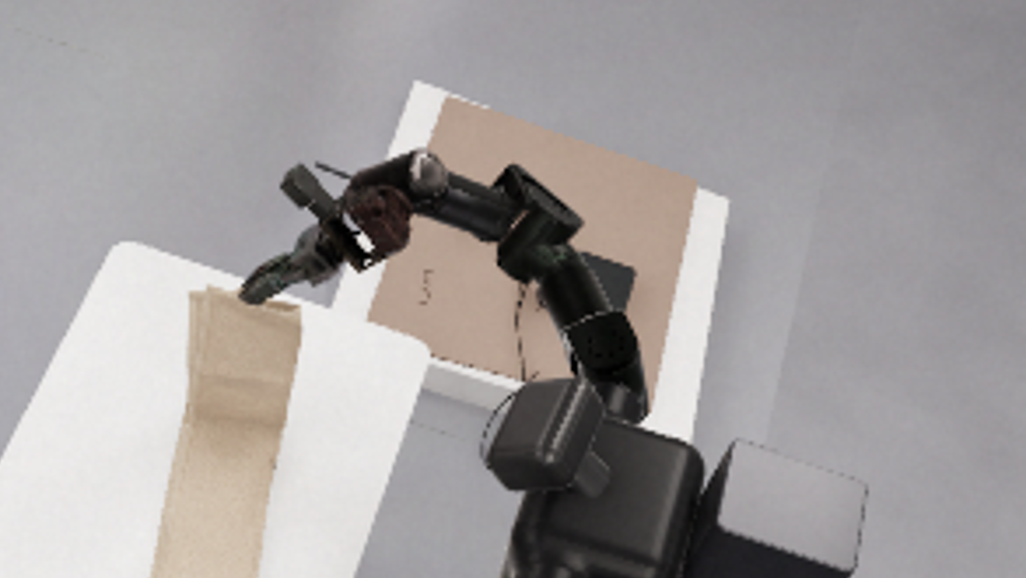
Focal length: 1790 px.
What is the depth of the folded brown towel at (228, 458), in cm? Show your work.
Real span ≈ 16.7 cm
Endpoints: (175, 451), (276, 465)
Span in the image = √((276 - 175)² + (465 - 451)²) = 102 px
Depth = focal length · real span / span in the image = 1790 · 16.7 / 102 = 293.1 cm
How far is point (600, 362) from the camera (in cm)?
242.2
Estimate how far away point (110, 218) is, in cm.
429.7
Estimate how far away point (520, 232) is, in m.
2.659
